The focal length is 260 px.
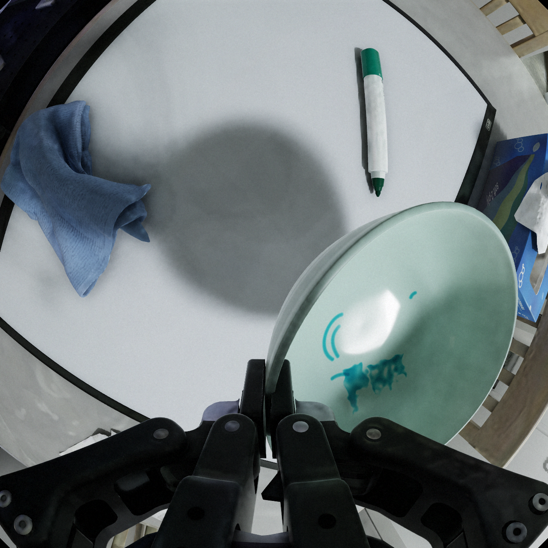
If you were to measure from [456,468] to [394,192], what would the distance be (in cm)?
23.4

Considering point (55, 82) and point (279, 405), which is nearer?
point (279, 405)

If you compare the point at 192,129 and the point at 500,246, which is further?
the point at 192,129

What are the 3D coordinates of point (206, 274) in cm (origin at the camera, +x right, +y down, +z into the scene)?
(-5.5, 0.1, 20.8)

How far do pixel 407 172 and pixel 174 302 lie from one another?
0.248 m

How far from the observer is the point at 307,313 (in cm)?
7.5

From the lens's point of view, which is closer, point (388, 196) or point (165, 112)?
point (165, 112)

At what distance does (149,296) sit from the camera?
0.666 feet

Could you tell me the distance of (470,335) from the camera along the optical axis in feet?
0.444

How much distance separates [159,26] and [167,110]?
106 millimetres

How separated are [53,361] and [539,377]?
0.723m

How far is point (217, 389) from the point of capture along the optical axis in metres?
0.231

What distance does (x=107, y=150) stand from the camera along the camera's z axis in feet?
0.567

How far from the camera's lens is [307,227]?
0.706ft

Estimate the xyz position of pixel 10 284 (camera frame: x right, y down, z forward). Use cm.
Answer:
(-27.1, 1.1, 17.3)

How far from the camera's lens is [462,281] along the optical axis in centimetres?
13.3

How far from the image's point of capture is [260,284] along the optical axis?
0.714ft
